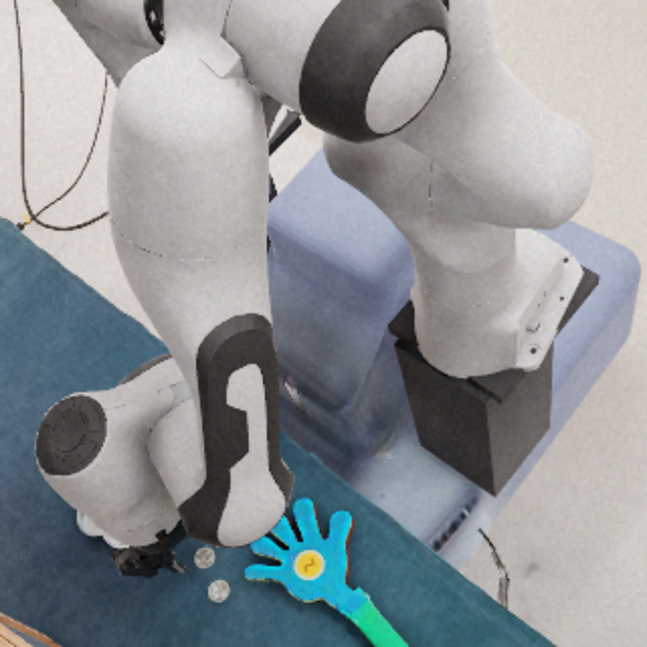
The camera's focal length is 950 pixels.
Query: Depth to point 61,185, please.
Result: Seen from the camera, point 61,185 lies at a depth of 2.36 metres.
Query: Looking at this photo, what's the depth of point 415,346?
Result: Point 415,346 lies at roughly 1.18 metres from the camera.
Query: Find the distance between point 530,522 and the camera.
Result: Seen from the camera, point 530,522 lies at a depth of 1.73 metres.
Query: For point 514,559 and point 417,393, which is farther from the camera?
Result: Of the two, point 514,559 and point 417,393, the farther is point 514,559.
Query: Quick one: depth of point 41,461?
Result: In camera coordinates, point 41,461 has a depth of 0.78 metres.
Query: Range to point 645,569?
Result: Point 645,569 appears at a camera distance of 1.65 metres.
